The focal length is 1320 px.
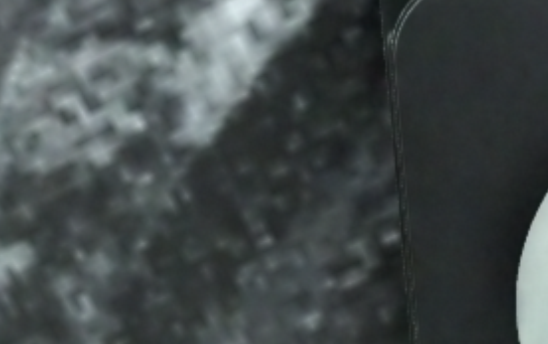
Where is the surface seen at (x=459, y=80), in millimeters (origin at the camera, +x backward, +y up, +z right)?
(-243, 17, 34)

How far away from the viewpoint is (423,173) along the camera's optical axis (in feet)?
0.811

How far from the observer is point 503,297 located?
25.1cm

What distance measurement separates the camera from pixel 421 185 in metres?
0.248

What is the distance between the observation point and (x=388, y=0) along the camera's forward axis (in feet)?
0.834

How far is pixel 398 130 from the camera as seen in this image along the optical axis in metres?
0.247

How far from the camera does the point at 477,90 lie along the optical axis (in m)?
0.243

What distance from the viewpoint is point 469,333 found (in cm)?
25.3

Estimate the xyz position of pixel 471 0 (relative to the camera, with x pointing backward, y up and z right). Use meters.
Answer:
(-0.240, 0.031, 0.036)

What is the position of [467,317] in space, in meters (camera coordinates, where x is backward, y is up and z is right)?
(-0.252, -0.028, 0.037)

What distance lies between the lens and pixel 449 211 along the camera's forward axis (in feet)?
0.815

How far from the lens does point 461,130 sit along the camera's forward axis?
0.804ft
